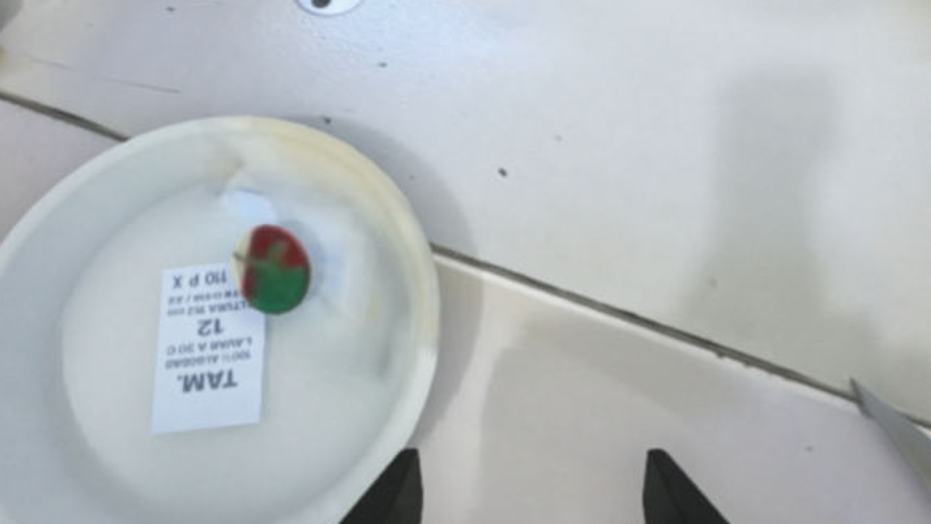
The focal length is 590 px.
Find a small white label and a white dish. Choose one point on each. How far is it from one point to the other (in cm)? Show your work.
Small white label: pixel (201, 308), depth ≈ 15.3 cm
White dish: pixel (101, 262), depth ≈ 15.9 cm
Difference across the image ≈ 3.2 cm
Depth difference = 15.9 - 15.3 = 0.6 cm
Straight-line distance = √(difference across the image² + depth difference²) = √(3.2² + 0.6²) = 3.3 cm
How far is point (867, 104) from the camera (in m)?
0.18
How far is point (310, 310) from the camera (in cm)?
15.5
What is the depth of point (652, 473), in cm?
10.6
